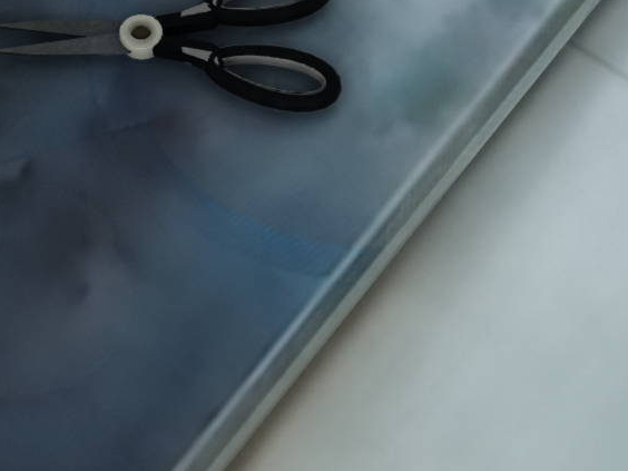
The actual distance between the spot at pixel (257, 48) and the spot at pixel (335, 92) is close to 0.05 metres.
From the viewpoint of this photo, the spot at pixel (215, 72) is 0.80 metres away.
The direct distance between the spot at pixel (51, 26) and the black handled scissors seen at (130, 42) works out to 0.05 metres.
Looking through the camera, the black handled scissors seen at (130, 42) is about 0.81 metres away.
